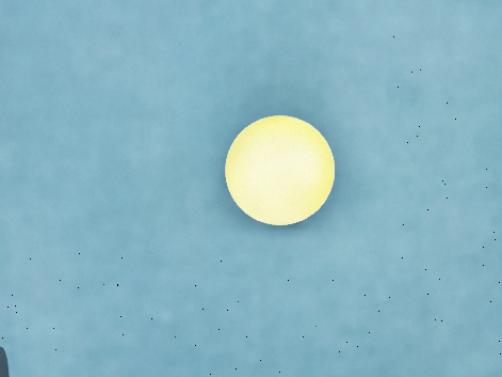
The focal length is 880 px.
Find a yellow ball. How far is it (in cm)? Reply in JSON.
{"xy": [269, 162], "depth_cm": 38.7}
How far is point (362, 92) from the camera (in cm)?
43.2
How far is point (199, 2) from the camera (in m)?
0.433
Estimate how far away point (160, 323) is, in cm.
44.7
